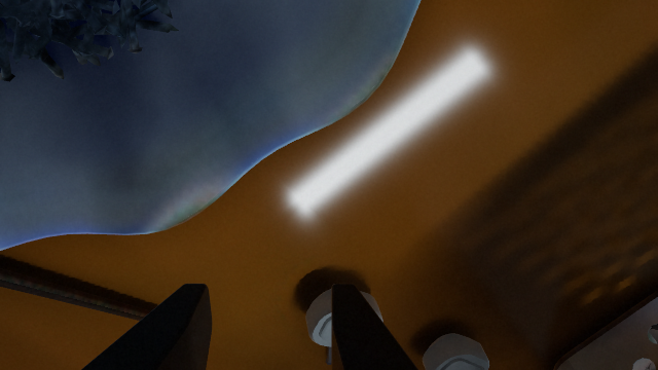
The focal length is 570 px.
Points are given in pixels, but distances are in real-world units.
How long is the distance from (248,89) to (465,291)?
11.1cm

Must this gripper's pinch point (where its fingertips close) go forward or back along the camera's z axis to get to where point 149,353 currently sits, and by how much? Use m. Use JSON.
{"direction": "back", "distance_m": 0.026}

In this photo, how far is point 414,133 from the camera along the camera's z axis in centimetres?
15.1

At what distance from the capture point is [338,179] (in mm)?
154

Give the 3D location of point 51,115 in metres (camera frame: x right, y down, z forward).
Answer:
(-0.057, -0.014, 0.118)

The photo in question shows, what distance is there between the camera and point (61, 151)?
0.119 m

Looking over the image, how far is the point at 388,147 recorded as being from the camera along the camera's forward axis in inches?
5.97

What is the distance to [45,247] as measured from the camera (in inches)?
5.85

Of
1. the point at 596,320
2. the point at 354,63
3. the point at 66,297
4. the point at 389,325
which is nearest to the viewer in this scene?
the point at 354,63

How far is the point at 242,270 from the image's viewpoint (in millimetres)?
166

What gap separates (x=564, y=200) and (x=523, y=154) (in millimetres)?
26

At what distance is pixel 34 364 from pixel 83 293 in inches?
1.44

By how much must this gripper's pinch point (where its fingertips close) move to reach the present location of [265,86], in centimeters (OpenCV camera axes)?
(-0.2, -4.2, 1.0)

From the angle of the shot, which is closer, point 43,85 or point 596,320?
point 43,85

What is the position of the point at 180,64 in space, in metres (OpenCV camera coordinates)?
(-0.030, -0.025, 0.118)

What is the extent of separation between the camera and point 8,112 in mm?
117

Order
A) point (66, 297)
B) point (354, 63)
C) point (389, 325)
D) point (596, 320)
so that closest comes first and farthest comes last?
point (354, 63) < point (66, 297) < point (389, 325) < point (596, 320)

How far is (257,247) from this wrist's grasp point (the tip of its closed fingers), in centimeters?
5.7

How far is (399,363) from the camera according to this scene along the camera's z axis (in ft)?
0.256

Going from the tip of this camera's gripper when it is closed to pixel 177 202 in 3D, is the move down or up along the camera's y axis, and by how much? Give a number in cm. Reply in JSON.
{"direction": "up", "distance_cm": 1.9}

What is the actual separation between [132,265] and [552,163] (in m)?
0.122

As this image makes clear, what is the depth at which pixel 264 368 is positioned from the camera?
0.635ft

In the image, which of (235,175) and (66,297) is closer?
(235,175)

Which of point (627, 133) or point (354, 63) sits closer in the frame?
point (354, 63)

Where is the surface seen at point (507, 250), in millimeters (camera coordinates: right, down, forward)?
(57, 21, 183)

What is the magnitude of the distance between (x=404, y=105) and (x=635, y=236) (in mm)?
103

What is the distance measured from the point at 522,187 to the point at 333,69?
0.084m
